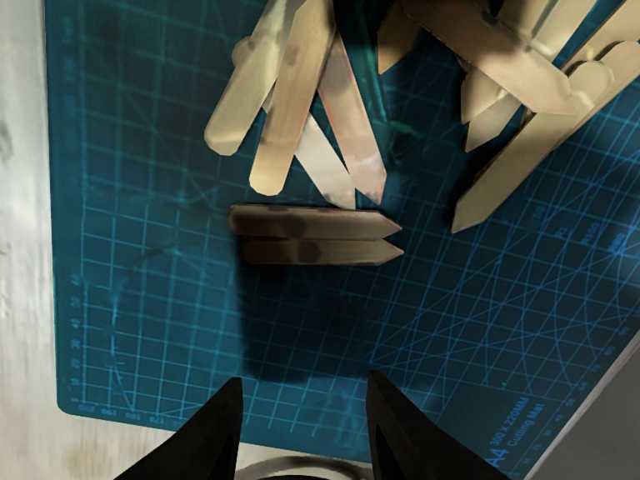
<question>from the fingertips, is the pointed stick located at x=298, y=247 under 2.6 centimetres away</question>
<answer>No</answer>
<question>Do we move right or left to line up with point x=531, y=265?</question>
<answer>right</answer>
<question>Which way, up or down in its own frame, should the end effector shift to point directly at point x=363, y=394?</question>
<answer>down</answer>
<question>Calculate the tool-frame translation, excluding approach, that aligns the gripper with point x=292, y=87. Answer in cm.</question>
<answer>0.2 left / 8.6 up</answer>
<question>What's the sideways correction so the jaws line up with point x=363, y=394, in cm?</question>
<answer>2.5 right</answer>
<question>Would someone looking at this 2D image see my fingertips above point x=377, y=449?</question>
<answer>Yes</answer>
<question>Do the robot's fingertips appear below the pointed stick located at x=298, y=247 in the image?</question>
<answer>Yes</answer>
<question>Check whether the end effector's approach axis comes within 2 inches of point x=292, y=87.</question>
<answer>No</answer>
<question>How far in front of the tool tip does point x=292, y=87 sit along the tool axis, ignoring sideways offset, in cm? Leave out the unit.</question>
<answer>2.3</answer>
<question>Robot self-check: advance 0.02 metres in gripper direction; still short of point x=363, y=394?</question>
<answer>Yes</answer>
